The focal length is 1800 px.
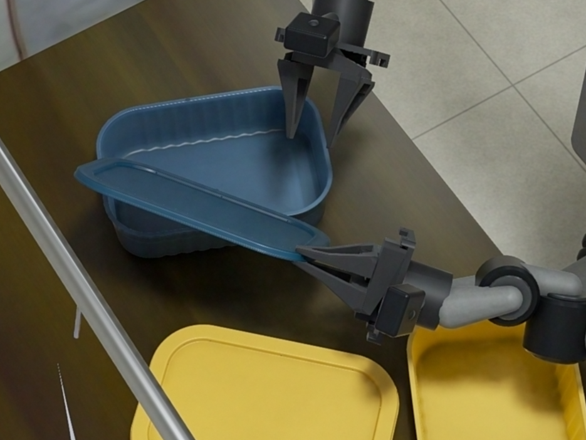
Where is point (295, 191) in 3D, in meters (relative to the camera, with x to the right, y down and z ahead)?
(0.003, -0.031, 1.963)

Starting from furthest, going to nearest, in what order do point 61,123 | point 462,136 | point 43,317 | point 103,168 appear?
point 462,136 → point 61,123 → point 43,317 → point 103,168

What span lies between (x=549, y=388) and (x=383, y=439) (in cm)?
20.4

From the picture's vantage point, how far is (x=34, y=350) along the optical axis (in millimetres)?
1870

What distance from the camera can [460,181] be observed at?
9.329ft

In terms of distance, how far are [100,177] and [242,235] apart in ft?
0.531

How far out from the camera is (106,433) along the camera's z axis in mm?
1821

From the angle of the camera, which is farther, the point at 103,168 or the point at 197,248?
the point at 197,248

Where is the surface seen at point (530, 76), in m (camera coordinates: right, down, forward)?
(0.388, -0.234, 2.945)

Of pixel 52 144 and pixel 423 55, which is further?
pixel 423 55

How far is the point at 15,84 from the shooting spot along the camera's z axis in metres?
2.044

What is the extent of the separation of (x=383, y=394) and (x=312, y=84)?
0.431 meters

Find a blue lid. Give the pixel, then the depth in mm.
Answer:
(251,234), 1700 mm

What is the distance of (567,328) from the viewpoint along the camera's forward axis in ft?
5.422

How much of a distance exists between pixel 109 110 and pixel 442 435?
0.537m

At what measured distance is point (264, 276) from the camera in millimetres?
1913

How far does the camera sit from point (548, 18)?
3006 millimetres

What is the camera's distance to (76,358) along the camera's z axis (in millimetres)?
1865
